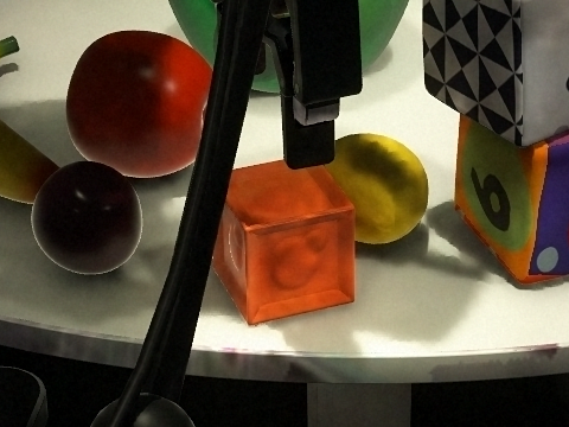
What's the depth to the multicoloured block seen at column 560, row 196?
0.986 meters

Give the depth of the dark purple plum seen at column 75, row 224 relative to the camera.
1.003 meters

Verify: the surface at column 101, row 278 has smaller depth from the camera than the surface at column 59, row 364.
yep

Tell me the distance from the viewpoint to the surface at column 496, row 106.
0.969 meters

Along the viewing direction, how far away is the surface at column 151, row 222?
1.071 meters

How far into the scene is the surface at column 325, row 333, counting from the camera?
0.984 meters

